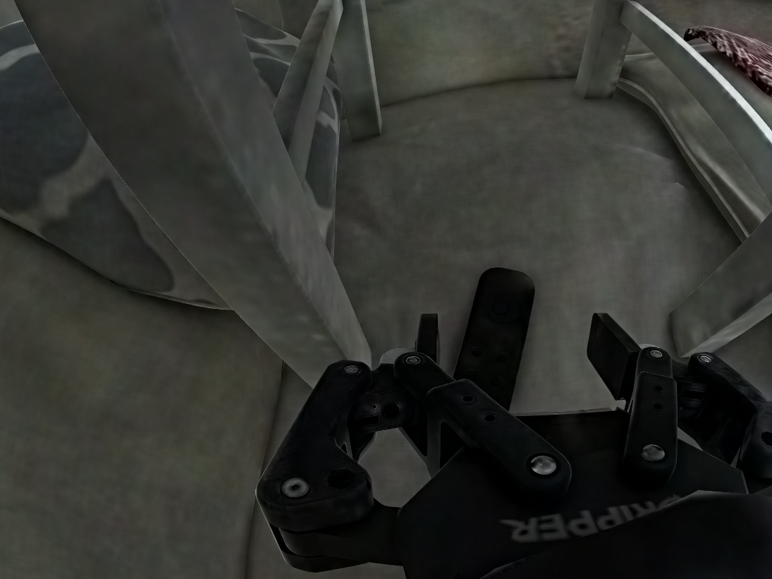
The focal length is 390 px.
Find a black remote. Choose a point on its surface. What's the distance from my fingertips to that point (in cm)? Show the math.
Where the fingertips would meet: at (512, 326), depth ≈ 16.9 cm
Black remote: at (477, 360), depth ≈ 21.1 cm
Forward = object depth - fingertip depth = 21.1 - 16.9 = 4.2 cm
Right of the fingertips ≈ -0.9 cm
Down from the fingertips ≈ 2.3 cm
Total distance = √(forward² + right² + down²) = √(4.2² + (-0.9)² + 2.3²) = 4.9 cm
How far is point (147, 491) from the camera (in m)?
0.130
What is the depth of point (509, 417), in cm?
8.3
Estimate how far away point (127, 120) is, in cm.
5.6
